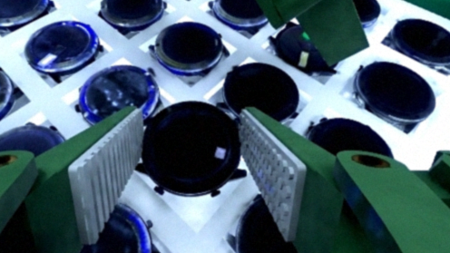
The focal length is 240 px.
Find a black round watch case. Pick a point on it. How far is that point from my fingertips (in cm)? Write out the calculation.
Where the fingertips would meet: pixel (191, 129), depth ≈ 12.0 cm
Black round watch case: pixel (183, 154), depth ≈ 11.4 cm
Ahead = object depth - fingertip depth = 11.4 - 12.0 = -0.6 cm
Right of the fingertips ≈ -0.3 cm
Down from the fingertips ≈ 1.2 cm
Straight-line distance = √(ahead² + right² + down²) = √((-0.6)² + (-0.3)² + 1.2²) = 1.4 cm
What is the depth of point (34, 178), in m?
0.043
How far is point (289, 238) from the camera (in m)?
0.060
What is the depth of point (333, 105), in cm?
15.6
